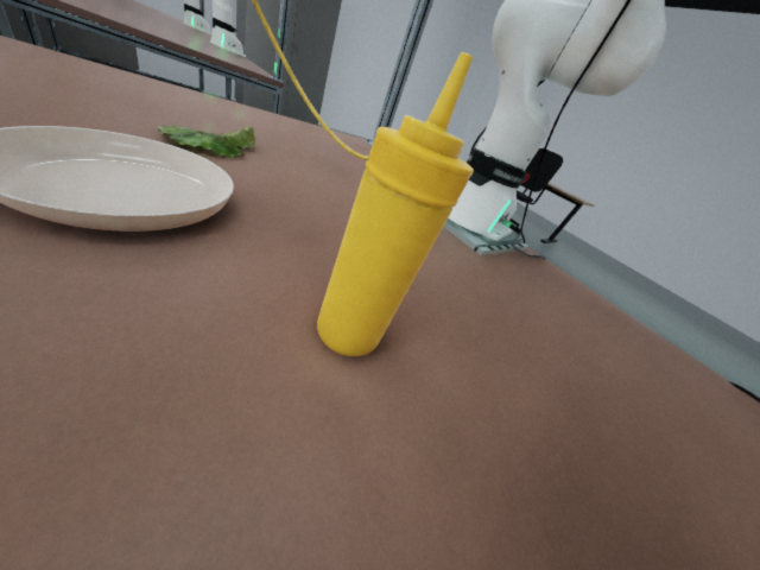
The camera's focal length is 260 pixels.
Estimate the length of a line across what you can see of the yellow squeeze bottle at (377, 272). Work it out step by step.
Physical size ≈ 5.6 cm
Endpoints: (338, 254), (409, 287)
Size in the image = √((409 - 338)² + (287 - 254)²) = 78 px
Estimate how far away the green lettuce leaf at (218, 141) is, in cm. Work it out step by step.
Physical size ≈ 14.5 cm
Endpoints: (174, 140), (255, 142)
Size in the image = √((255 - 174)² + (142 - 140)²) = 81 px
Depth = focal length × physical size / size in the image = 260 × 14.5 / 81 = 46.5 cm
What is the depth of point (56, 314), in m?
0.168
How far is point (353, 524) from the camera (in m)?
0.140
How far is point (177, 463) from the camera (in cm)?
13.4
